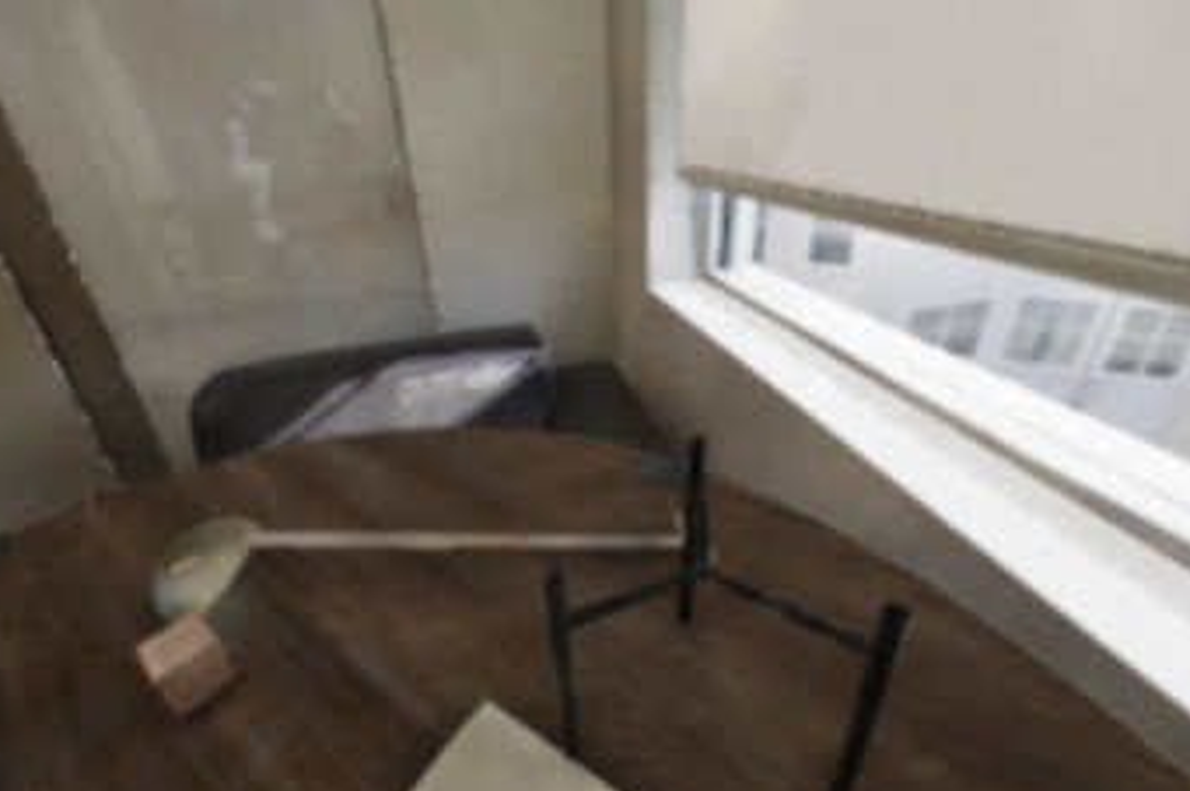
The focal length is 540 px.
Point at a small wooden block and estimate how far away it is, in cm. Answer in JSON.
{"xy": [173, 666], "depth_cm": 25.6}
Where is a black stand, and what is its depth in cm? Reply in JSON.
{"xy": [876, 663], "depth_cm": 16.0}
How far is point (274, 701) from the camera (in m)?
0.267
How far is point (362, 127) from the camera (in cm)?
144.7
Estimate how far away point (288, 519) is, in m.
0.392
